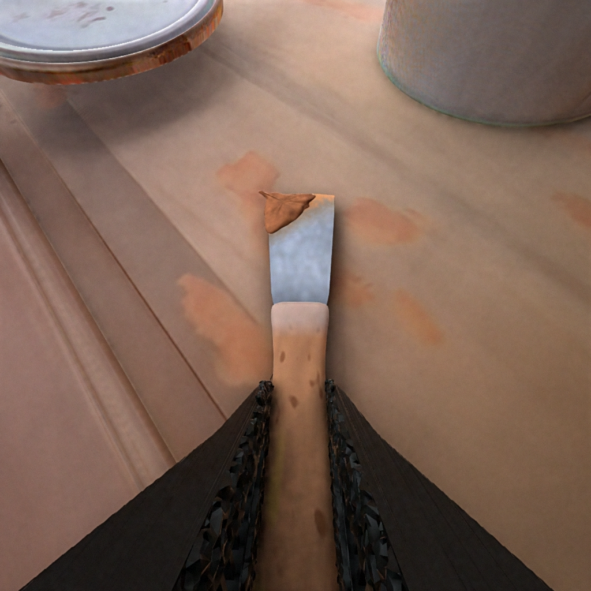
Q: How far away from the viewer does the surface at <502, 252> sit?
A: 129mm
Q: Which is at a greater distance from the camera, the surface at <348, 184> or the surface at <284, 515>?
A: The surface at <348, 184>
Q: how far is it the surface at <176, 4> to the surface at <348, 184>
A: 192mm
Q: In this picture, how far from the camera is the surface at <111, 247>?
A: 143mm
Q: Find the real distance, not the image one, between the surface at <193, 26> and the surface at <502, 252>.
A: 240mm
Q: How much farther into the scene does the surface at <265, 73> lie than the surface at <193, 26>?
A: 26mm
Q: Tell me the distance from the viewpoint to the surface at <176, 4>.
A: 185mm
